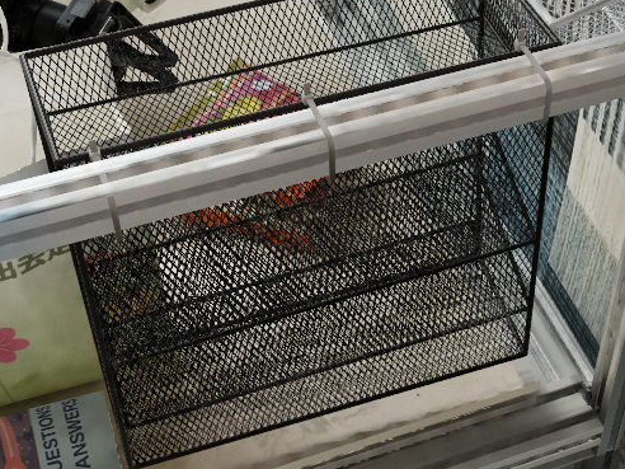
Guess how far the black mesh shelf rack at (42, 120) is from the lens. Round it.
77 cm.
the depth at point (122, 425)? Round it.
90 cm.
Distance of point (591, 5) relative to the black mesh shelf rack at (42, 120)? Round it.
35 cm.
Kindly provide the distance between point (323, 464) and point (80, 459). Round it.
20 cm.
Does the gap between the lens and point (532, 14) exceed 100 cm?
Nope.
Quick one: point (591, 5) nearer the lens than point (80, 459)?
Yep.
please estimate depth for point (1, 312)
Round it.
98 cm.
